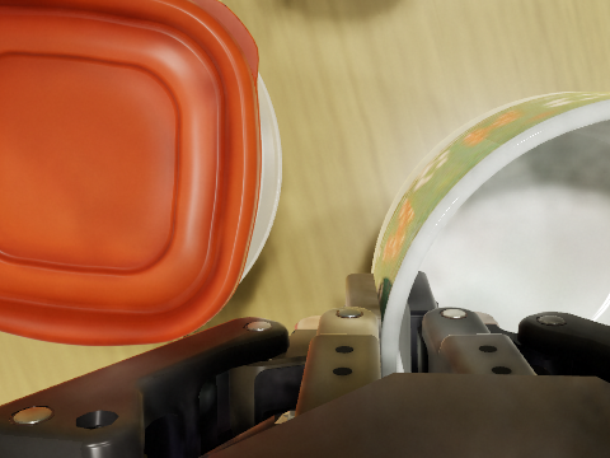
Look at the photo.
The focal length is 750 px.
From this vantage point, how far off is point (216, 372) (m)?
0.13
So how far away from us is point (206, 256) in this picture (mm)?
241
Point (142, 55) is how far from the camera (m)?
0.23
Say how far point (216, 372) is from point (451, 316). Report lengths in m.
0.05
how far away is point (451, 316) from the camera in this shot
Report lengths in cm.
15
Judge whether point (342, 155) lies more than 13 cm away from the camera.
yes
